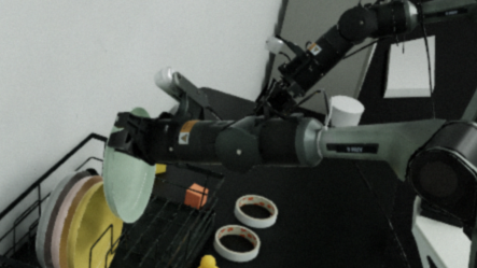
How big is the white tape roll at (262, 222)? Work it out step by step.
True size ≈ 9.0 cm
Opposite edges: (234, 207), (276, 215)
Apparent size = √((276 − 234)² + (215 − 207)²) = 43 px
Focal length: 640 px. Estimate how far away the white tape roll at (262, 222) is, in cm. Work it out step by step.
Distance from the camera = focal length × true size ÷ apparent size = 640 × 9.0 ÷ 43 = 134.0 cm
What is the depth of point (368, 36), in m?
1.119
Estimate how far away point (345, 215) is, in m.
1.437
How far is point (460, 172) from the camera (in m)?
0.609
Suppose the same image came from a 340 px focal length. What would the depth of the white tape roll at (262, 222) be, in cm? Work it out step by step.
Distance from the camera = focal length × true size ÷ apparent size = 340 × 9.0 ÷ 43 = 71.2 cm
